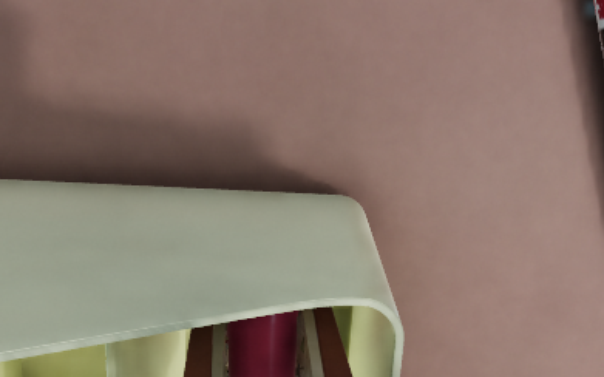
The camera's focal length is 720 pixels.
Checking: how far is pixel column 294, row 135 from my camera right now? Answer in inches. Answer in JSON.
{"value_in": 7.4}
Now find how far pixel column 132, row 20 is from pixel column 465, row 11. Answer in inches. Answer in JSON.
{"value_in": 3.2}
Distance of pixel column 294, row 135 relative to pixel column 471, row 323? Answer in inches. Answer in JSON.
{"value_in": 2.8}
Pixel column 258, row 258 and pixel column 592, row 254: which is further from the camera? Answer in JSON.
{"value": "pixel column 592, row 254"}
Please tell me the depth of pixel column 132, row 20 as seen from the camera. Answer in inches. Answer in JSON.
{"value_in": 7.0}
what depth is pixel column 465, row 11 at
Answer in inches. Answer in JSON.
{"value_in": 7.1}
How far from the camera would you say pixel column 442, row 45 is? Answer in inches. Answer in JSON.
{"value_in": 7.1}
